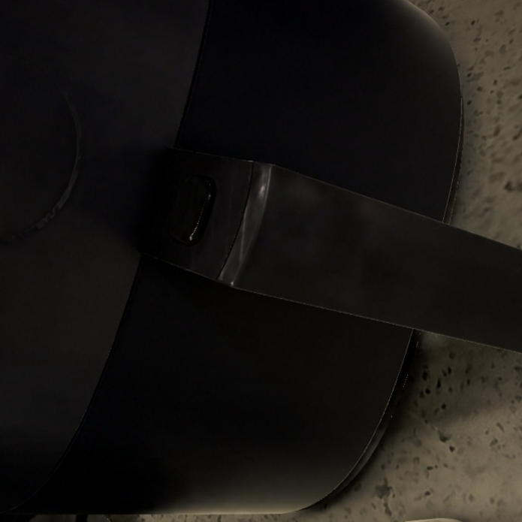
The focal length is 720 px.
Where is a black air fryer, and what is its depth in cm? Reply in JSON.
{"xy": [315, 239], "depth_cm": 19.0}
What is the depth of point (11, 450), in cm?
21.1
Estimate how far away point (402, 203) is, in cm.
29.1
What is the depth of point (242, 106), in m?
0.23
